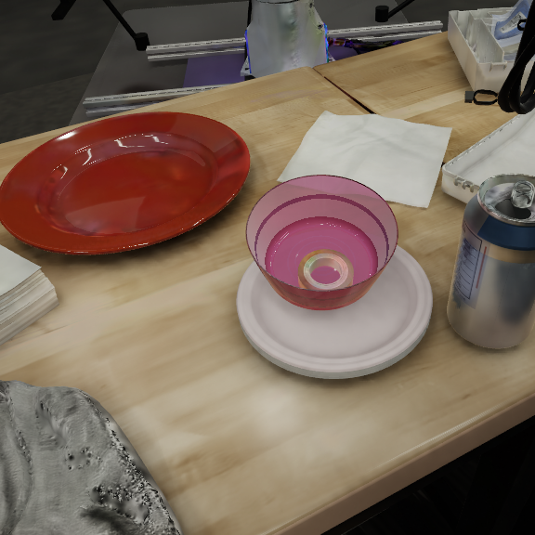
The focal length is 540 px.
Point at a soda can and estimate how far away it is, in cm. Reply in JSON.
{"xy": [495, 236], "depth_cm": 34.1}
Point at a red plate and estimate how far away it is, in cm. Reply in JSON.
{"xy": [144, 184], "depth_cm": 58.9}
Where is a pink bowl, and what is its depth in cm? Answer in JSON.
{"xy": [277, 240], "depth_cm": 47.3}
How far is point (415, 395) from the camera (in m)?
0.387
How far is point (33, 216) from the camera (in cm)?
53.3
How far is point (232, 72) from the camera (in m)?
1.112
